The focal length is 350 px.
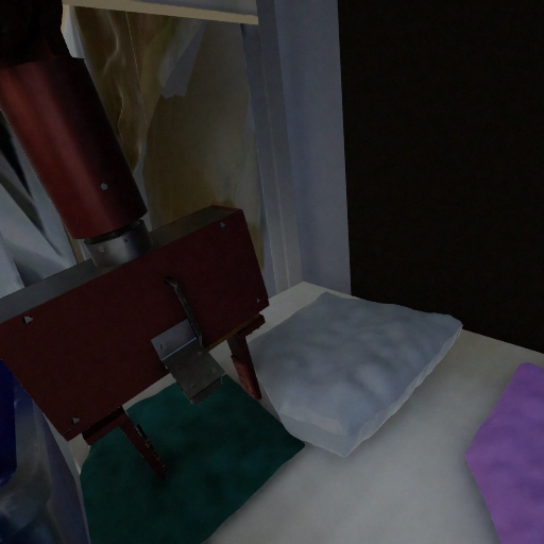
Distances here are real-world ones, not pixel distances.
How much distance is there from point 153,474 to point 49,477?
106 millimetres

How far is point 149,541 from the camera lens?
0.750 feet

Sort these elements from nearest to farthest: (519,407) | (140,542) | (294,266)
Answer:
(140,542)
(519,407)
(294,266)

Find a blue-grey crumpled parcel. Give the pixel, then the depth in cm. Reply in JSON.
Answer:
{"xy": [334, 344], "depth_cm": 30.7}

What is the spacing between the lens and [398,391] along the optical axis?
264mm

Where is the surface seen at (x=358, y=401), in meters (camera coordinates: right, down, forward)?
(0.061, 0.092, 0.248)

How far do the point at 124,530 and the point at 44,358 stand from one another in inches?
5.50

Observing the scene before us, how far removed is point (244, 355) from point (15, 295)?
0.164 m

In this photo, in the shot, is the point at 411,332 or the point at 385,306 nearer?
the point at 411,332

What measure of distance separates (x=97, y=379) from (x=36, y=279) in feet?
1.780

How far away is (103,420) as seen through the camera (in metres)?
0.226

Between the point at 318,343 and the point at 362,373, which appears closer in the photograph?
the point at 362,373

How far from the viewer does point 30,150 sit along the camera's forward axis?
17.4 centimetres

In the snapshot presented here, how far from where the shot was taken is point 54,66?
16.2cm

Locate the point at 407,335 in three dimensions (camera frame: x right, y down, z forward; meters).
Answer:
(0.119, 0.055, 0.306)

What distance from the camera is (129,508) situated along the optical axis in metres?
0.250

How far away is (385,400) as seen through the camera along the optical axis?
0.840 ft

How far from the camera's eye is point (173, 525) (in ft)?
0.773
